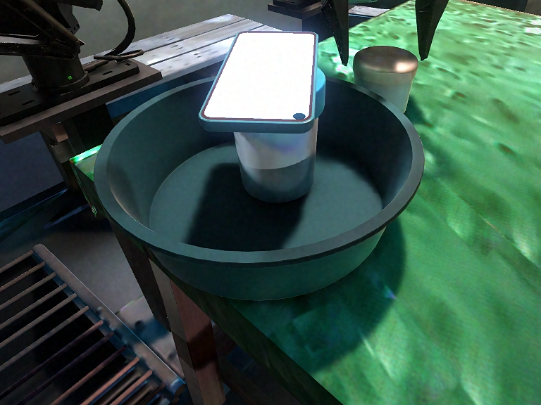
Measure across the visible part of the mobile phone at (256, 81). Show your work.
Actual size: about 7.7 cm
Edge pixels: (214, 80), (316, 83)
Size in pixels = sqrt((316 - 214)^2 + (83 - 80)^2) = 102 px
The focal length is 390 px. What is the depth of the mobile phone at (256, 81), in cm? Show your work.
Distance from the camera = focal length * actual size / size in pixels = 390 * 7.7 / 102 = 29.4 cm
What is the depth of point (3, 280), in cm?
105.9
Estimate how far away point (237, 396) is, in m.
0.832
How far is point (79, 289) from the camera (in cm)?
97.9
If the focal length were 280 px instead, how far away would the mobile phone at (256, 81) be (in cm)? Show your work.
Distance from the camera = focal length * actual size / size in pixels = 280 * 7.7 / 102 = 21.1 cm
